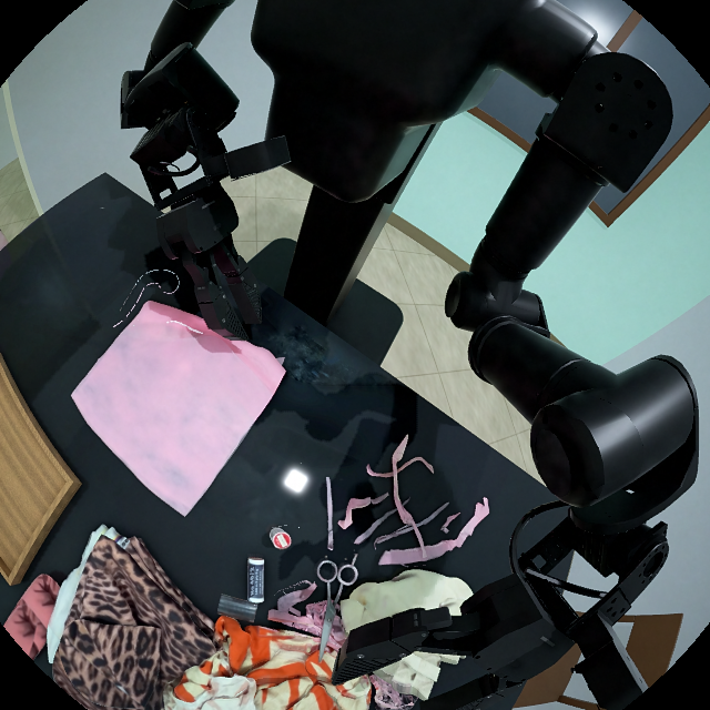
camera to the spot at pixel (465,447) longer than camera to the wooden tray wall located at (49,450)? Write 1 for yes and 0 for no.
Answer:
1
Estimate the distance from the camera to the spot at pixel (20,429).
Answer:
23.9 cm.
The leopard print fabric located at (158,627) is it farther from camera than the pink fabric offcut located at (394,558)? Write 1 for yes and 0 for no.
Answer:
0
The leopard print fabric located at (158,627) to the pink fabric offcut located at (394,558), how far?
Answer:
32.7 cm.
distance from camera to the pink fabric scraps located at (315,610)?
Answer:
29.5 cm.
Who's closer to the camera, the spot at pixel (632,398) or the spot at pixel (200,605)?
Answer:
The spot at pixel (632,398).
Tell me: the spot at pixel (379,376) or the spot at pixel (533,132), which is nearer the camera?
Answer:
The spot at pixel (379,376).
